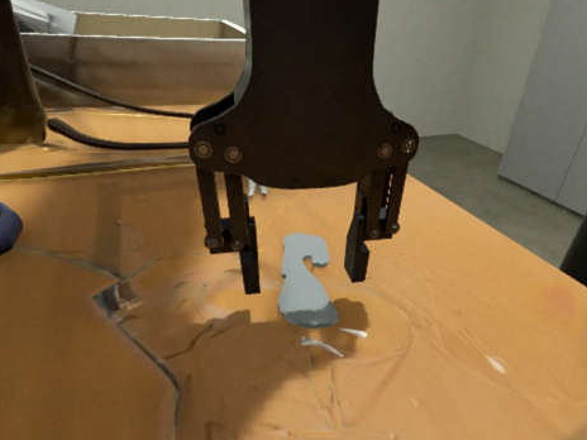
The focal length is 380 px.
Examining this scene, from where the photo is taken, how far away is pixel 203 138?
144 millimetres

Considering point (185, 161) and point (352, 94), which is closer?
point (352, 94)

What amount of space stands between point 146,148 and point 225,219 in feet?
0.874

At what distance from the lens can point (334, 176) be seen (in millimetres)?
159

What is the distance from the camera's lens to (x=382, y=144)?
0.155m

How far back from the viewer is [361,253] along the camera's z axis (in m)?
0.184

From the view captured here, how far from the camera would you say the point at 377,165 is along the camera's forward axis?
15.9 cm

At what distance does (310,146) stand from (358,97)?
2.5 cm

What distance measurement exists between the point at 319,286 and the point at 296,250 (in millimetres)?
39

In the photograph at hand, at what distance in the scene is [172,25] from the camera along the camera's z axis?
82.8 centimetres

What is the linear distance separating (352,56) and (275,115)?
0.034 meters

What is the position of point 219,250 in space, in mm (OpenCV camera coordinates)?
(-31, 15, 176)

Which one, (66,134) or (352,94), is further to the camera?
(66,134)

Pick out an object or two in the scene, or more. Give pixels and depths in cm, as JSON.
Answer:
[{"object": "long slender scissors", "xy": [86, 170], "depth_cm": 35.4}]

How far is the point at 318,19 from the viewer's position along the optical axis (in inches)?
5.21

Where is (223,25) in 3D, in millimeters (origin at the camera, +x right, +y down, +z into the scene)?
(-127, -373, 829)

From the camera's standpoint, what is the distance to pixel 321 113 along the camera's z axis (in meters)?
0.146

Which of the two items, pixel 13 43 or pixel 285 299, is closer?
pixel 285 299
